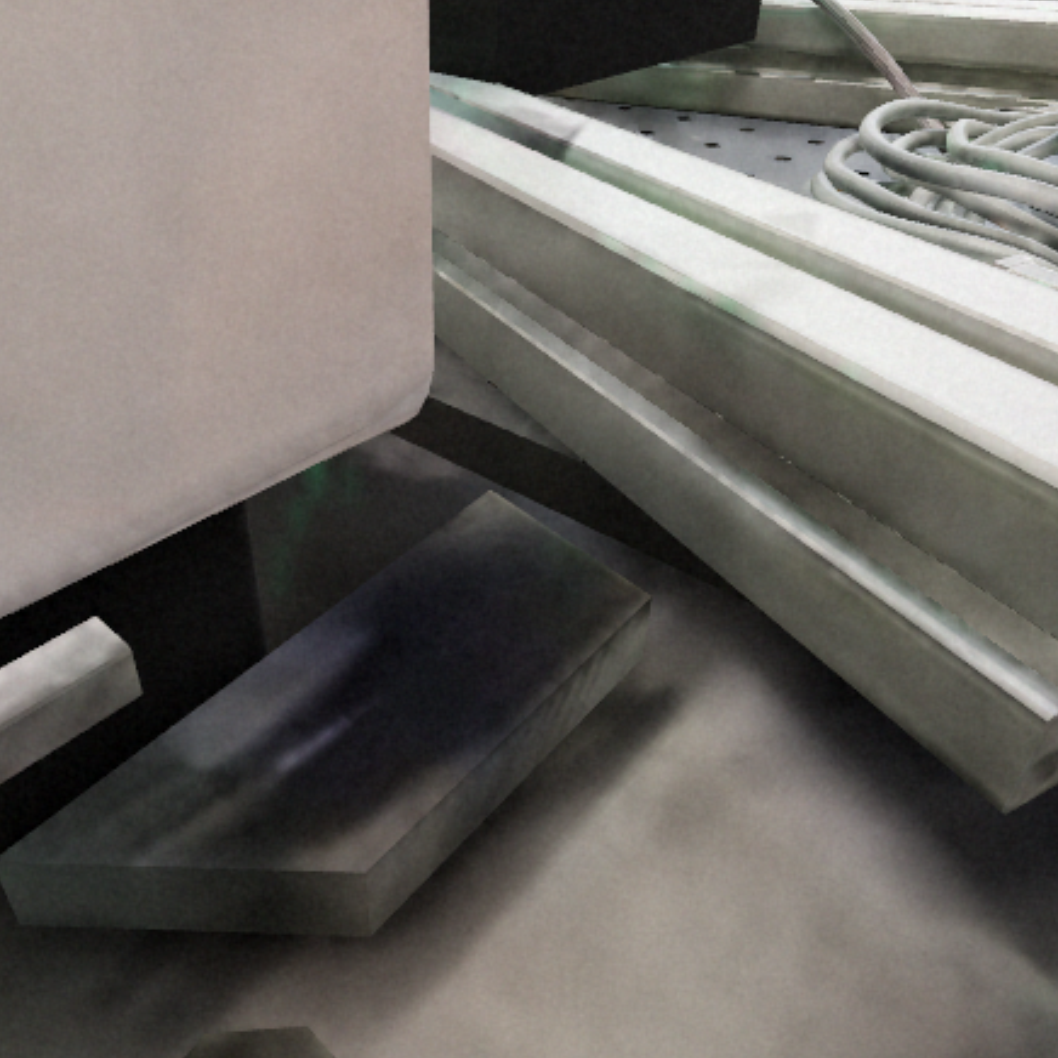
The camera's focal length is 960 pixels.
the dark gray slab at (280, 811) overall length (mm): 77
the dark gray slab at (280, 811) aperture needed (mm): 35
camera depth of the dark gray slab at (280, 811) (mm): 107
